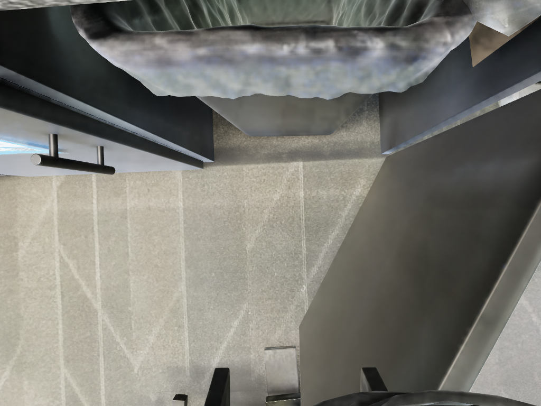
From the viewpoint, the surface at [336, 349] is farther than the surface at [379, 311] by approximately 0.09 metres.
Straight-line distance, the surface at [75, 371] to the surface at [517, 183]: 1.09 metres.
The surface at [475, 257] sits 0.30 metres from the camera.
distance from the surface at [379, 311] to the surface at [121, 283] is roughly 0.75 metres
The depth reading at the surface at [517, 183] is 0.29 metres.
